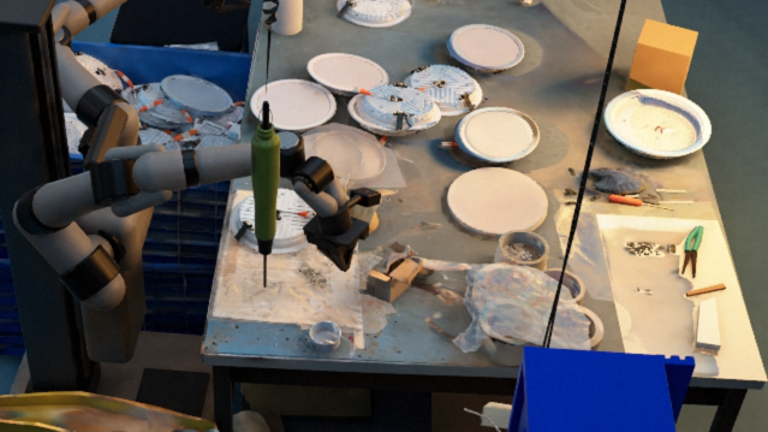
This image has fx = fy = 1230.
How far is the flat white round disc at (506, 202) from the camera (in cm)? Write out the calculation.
Actual size ≈ 19.9 cm
Edge pixels: (447, 202), (547, 202)
Size in pixels = 547 - 447 = 100 px
Distance from the camera = focal length · actual size / size in pixels = 1230 · 19.9 / 100 = 244.8 cm
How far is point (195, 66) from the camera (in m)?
3.066
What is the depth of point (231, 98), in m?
3.056
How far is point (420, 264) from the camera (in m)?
2.163
